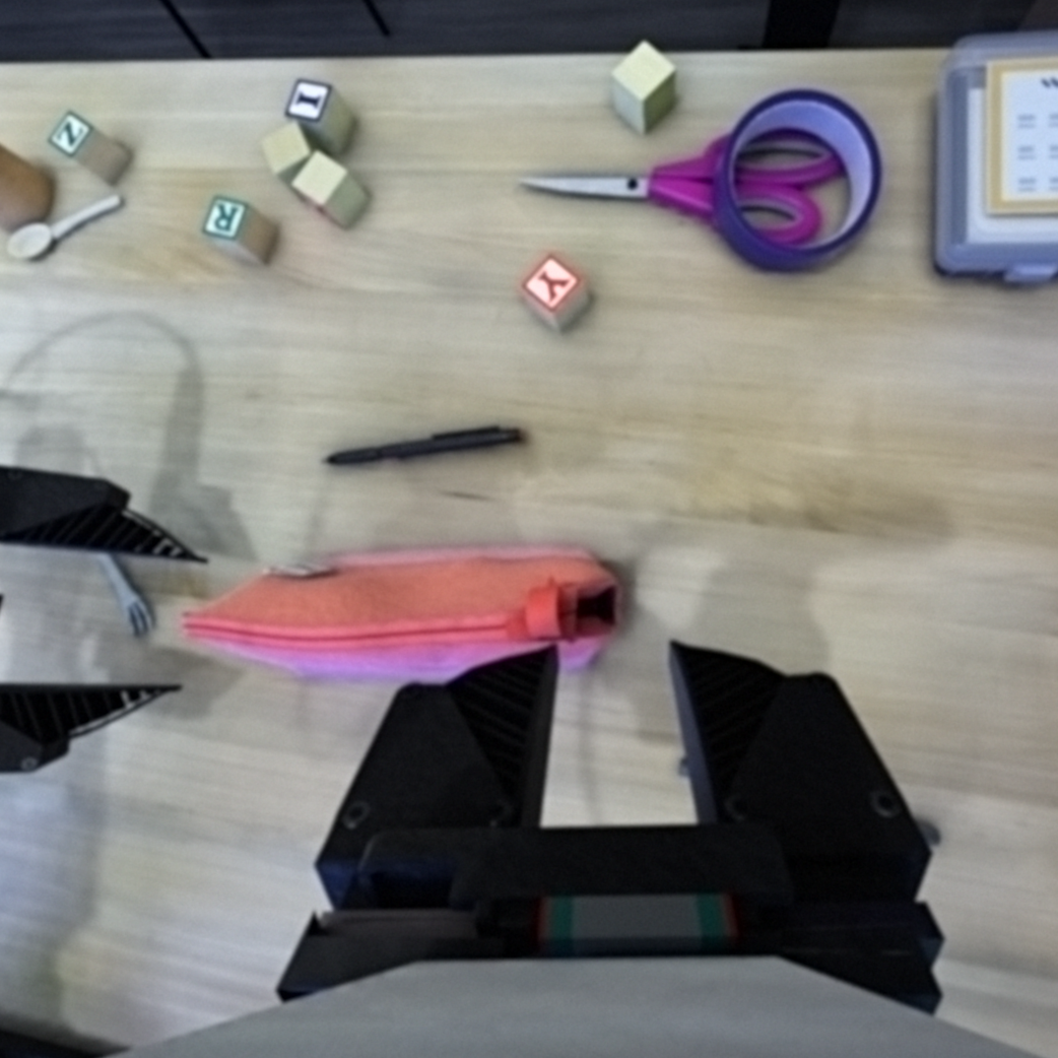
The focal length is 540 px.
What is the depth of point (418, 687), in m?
0.148
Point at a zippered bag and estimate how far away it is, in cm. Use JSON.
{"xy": [575, 601], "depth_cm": 26.0}
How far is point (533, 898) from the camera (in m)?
0.084
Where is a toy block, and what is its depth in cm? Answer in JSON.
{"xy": [239, 217], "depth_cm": 36.2}
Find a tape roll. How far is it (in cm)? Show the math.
Position in the image: (813, 118)
Edge pixels: (725, 146), (868, 218)
Size in the image = sqrt((868 - 725)^2 + (218 - 146)^2) = 160 px
Physical size: about 9.2 cm
Distance = focal length * physical size / size in the image = 540 * 9.2 / 160 = 31.1 cm
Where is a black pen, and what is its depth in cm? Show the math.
Position in the image: (340, 458)
Edge pixels: (316, 461), (507, 433)
Size in the image = sqrt((507 - 316)^2 + (461 - 433)^2) = 193 px
Physical size: about 13.3 cm
Distance = focal length * physical size / size in the image = 540 * 13.3 / 193 = 37.2 cm
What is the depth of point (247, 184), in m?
0.398
